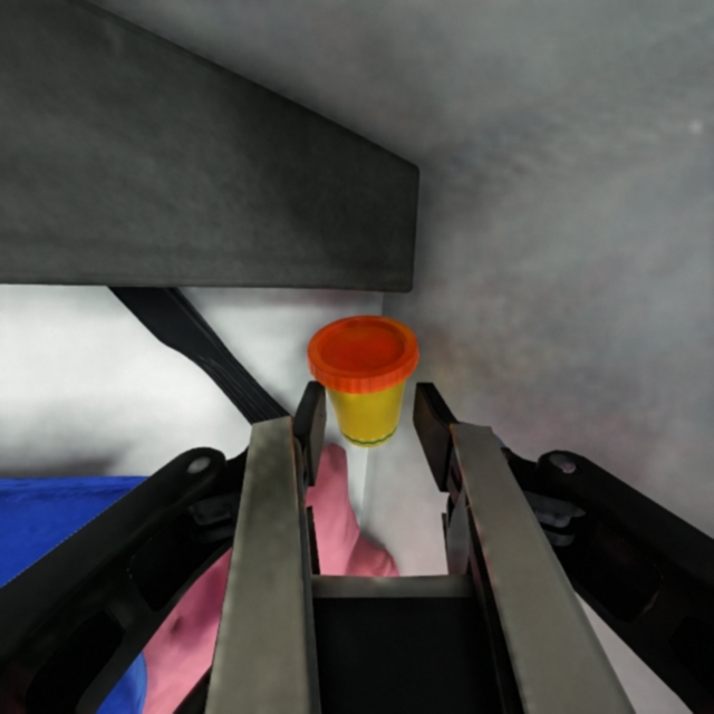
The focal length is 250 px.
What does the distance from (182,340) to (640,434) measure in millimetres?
148

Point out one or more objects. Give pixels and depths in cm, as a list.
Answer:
- black plastic knife (186, 333): 9.1 cm

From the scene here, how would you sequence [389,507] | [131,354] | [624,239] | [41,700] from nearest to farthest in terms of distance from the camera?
[41,700], [624,239], [131,354], [389,507]

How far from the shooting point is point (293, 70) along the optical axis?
0.06 metres

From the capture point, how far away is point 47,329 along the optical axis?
2.94 inches

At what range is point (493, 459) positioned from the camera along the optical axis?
54mm

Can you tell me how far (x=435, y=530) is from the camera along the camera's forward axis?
0.460 feet

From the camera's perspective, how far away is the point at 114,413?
0.09 meters

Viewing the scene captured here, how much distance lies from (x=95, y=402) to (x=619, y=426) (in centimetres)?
16.9

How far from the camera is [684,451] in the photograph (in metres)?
0.06

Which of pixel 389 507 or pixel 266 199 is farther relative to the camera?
pixel 389 507

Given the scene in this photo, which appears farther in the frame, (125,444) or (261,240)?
(125,444)

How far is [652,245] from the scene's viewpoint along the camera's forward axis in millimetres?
61

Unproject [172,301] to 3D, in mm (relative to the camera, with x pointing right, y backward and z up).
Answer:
(-64, -86, 19)

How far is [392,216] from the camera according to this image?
0.10m

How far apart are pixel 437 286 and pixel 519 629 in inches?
4.21

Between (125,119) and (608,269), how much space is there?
0.12 meters

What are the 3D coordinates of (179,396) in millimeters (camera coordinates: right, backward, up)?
(-72, -100, -16)
